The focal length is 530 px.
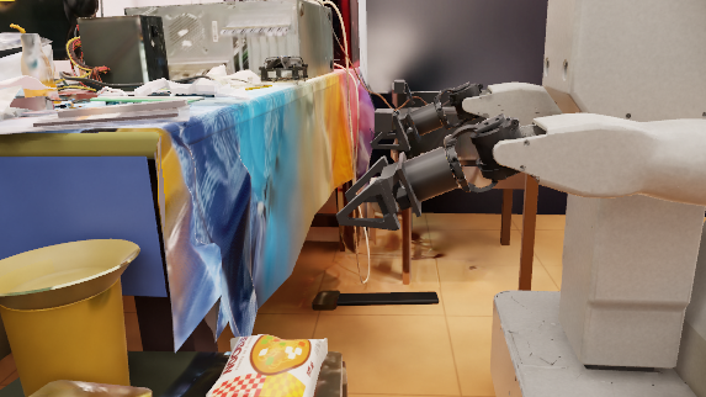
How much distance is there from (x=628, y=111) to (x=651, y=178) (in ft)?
0.686

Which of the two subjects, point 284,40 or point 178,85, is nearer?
point 178,85

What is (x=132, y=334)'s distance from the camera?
159.7 cm

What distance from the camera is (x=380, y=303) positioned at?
1729 mm

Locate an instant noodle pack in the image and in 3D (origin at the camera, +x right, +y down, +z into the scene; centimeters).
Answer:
(279, 388), at (-7.7, 19.7, 54.5)

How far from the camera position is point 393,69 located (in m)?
2.507

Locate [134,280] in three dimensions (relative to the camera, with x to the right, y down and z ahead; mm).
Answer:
(-259, 97, 621)

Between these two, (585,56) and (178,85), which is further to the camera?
(178,85)

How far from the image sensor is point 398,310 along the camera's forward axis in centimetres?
170.3

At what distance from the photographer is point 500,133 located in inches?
25.19

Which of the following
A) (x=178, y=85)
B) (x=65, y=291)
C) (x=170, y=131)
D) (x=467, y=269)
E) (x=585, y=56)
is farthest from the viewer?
(x=467, y=269)

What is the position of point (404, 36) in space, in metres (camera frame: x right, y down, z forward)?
(0.236, -0.744, 2.459)

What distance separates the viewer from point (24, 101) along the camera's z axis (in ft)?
2.530

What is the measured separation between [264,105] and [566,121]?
19.30 inches

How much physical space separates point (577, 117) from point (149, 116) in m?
0.509

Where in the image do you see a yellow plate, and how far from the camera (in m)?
[51,274], 0.567 m

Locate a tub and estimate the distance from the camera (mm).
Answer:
(90,323), 506 mm

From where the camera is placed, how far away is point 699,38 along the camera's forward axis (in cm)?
75.9

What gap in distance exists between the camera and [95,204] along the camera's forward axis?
1.970 ft

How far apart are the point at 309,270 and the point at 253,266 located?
3.783 ft
